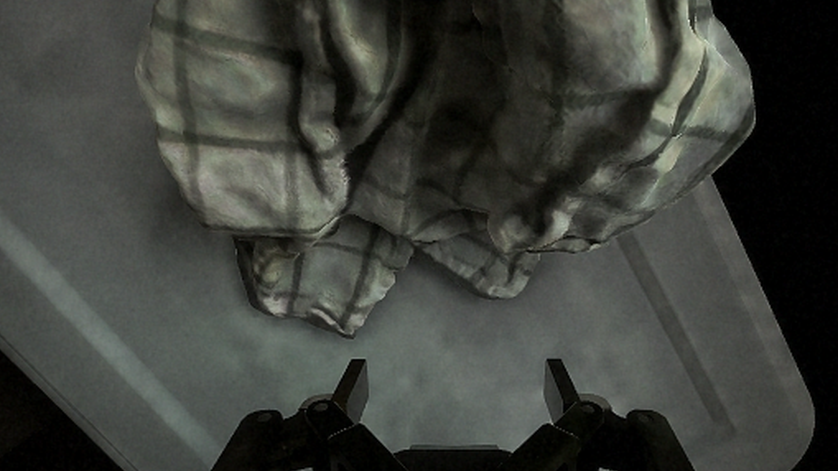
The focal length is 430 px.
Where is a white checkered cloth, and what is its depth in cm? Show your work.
Position in the image: (366, 51)
Edges: (144, 103), (753, 103)
Span in the image = 753 - 144 = 609 px
True span ≈ 21.0 cm
Distance = focal length × true span / span in the image = 430 × 21.0 / 609 = 14.8 cm
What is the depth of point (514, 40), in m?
0.125
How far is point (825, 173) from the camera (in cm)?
36.4
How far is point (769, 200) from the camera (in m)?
0.371
